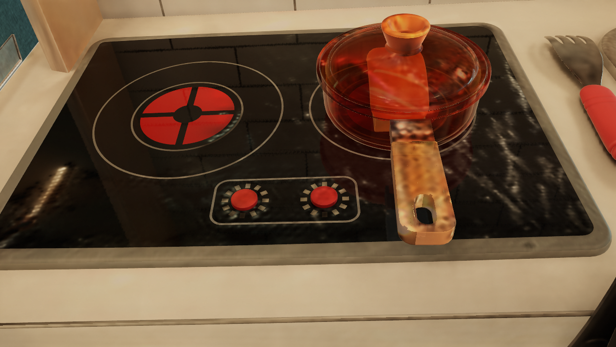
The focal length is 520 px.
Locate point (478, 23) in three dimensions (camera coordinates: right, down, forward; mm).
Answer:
(115, -101, 351)

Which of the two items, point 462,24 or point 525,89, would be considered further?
point 462,24

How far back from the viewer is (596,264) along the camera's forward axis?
0.211 m

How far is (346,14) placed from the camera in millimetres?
380

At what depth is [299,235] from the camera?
0.224m

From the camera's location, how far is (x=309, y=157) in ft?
0.856

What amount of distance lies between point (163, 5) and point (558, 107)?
279mm

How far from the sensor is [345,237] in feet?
0.730

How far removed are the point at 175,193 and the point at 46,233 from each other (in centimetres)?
5.9

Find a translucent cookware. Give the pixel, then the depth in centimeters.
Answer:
(410, 69), 24.3 centimeters

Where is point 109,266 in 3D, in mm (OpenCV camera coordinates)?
(-85, 40, 221)

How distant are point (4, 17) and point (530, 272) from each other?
1.952 feet

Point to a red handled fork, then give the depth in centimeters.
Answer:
(580, 54), 30.2 centimeters

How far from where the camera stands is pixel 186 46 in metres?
0.349

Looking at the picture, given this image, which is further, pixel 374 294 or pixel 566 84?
pixel 566 84

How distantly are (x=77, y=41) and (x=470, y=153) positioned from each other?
26.7 centimetres

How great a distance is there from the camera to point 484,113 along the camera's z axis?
27.9 centimetres

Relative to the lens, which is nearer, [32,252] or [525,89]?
[32,252]

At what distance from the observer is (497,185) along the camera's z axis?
240 millimetres
